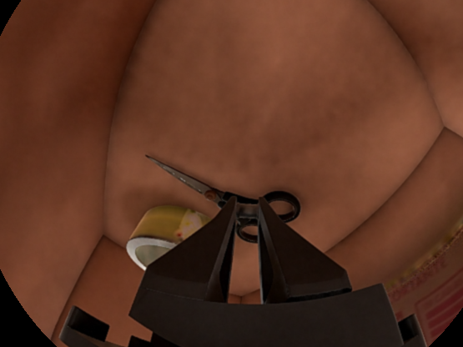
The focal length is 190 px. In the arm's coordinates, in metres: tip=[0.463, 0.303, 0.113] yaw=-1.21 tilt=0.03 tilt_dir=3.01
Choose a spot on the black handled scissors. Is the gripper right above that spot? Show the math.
Black handled scissors: pixel (207, 192)
Spot straight below the gripper: (248, 179)
Offset right in the image ≈ -0.031 m
Offset up in the image ≈ -0.009 m
Image right, in the arm's axes = (cos(yaw), sin(yaw)) = (cos(-1.21), sin(-1.21)) = (0.353, -0.936)
Image up, in the arm's axes = (-sin(yaw), cos(yaw)) = (0.936, 0.353)
Move = offset right · image right + offset up · image up = -0.031 · (0.353, -0.936) + (-0.009) · (0.936, 0.353) = (-0.019, 0.026) m
New position = tip + move = (0.463, 0.303) + (-0.019, 0.026) = (0.444, 0.329) m
Length of the move = √((-0.019)² + 0.026²) = 0.032 m
Lined up (within 0.02 m)? 0.032 ≥ 0.02, so no
